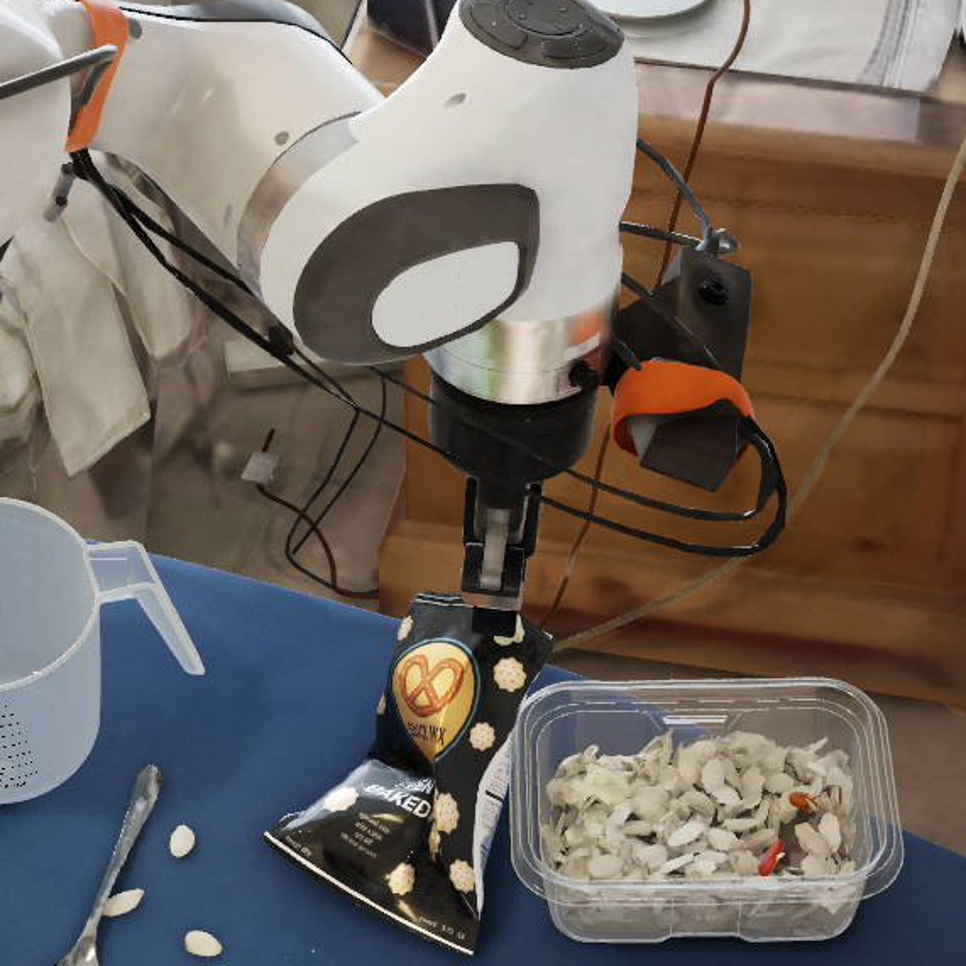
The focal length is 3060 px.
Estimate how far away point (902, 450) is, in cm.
264.7
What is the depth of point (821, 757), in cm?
155.6
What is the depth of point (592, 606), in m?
2.837
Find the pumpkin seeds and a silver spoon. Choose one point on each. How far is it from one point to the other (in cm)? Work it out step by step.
Pumpkin seeds: at (721, 779), depth ≈ 154.6 cm
Silver spoon: at (136, 816), depth ≈ 160.3 cm
Difference across the image ≈ 29.8 cm
Depth difference = 160.3 − 154.6 = 5.7 cm
Straight-line distance = √(difference across the image² + depth difference²) = √(29.8² + 5.7²) = 30.3 cm
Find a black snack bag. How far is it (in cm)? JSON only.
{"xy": [437, 839], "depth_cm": 152.0}
